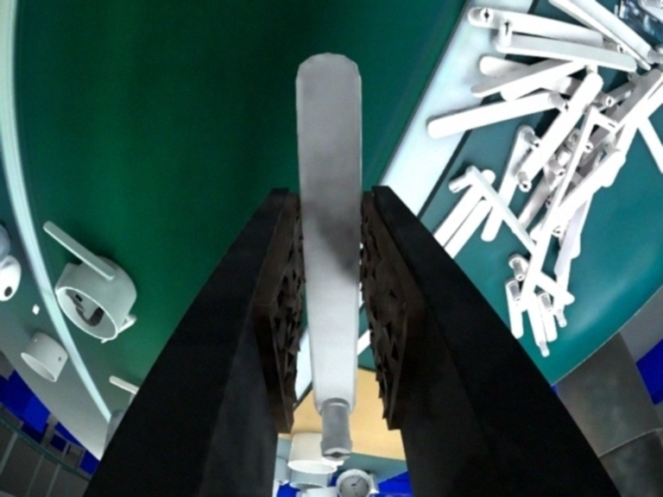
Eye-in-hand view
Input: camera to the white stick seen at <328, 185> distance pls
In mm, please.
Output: 72 mm.
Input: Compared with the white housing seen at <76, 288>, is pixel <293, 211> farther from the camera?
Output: No.
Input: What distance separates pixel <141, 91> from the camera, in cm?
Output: 21.9 cm.
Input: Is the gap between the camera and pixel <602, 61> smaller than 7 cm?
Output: No.
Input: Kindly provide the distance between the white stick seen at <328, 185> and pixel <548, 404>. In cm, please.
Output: 6.0 cm.
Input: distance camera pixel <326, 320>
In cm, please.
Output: 8.6 cm.
